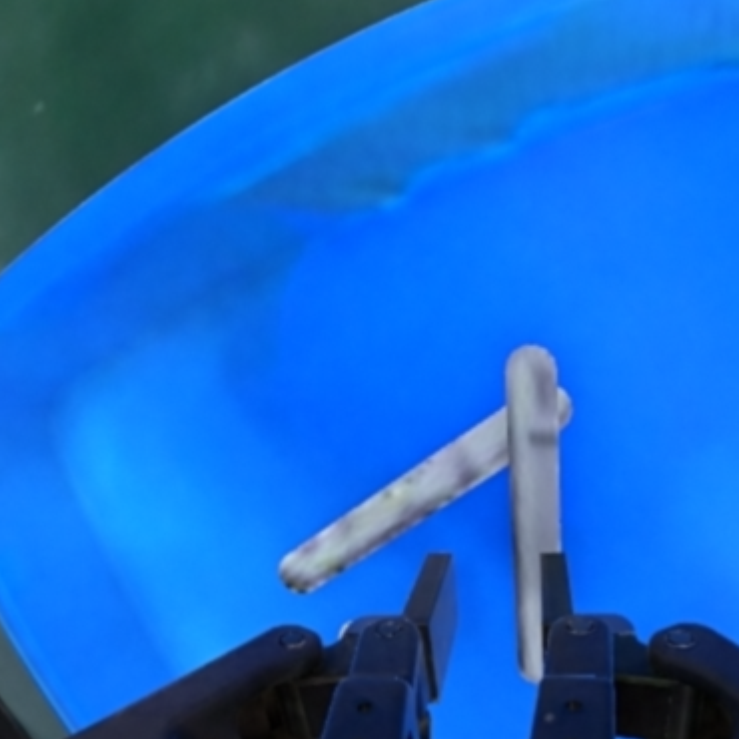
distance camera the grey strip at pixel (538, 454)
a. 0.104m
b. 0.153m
b
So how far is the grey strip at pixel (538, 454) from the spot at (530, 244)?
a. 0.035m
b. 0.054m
b
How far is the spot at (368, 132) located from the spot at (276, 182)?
0.024m
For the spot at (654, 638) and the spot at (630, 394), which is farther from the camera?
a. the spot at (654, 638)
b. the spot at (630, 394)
b
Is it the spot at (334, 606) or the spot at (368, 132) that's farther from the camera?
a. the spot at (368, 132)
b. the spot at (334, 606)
b
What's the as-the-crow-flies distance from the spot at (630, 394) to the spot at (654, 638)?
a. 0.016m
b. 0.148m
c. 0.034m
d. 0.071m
d
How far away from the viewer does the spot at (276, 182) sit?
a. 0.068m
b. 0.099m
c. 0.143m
c
